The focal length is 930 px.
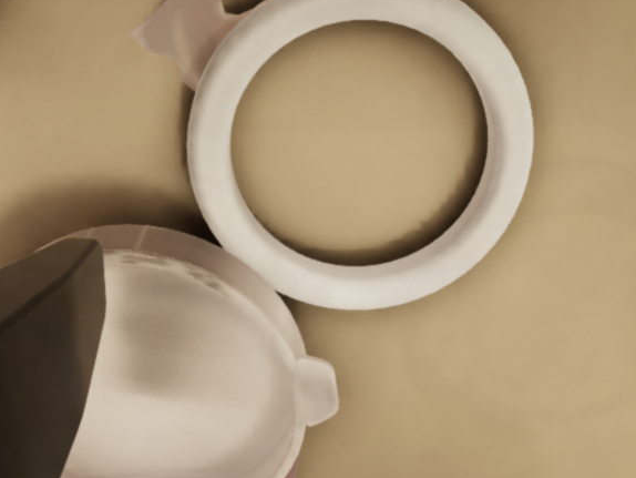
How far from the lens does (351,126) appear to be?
163mm

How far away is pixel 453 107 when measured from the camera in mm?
162

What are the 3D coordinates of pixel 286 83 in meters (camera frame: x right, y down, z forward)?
(-0.005, -0.026, 0.160)

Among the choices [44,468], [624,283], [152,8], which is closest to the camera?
[44,468]

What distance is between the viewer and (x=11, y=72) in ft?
0.515

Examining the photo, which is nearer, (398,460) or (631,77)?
(631,77)

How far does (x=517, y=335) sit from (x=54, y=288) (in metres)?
0.109

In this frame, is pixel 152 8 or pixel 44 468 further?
pixel 152 8

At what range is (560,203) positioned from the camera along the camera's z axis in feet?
0.556

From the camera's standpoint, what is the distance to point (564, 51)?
0.159 meters

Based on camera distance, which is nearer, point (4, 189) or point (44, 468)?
point (44, 468)

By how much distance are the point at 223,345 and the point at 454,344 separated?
0.146 feet

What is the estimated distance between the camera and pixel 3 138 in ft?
0.529

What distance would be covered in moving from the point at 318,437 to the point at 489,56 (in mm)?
82

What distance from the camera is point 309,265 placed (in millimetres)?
166

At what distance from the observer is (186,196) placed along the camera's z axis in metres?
0.166

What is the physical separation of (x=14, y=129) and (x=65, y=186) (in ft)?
0.043

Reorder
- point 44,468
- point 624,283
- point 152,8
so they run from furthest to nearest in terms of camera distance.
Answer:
point 624,283 → point 152,8 → point 44,468

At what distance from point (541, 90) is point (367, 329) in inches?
2.14

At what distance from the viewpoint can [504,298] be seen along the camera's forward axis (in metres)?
0.176

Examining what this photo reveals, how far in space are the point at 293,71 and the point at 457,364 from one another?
0.065 m

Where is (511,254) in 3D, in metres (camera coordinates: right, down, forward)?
(0.036, 0.003, 0.173)

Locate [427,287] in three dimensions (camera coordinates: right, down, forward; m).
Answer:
(0.019, 0.009, 0.167)
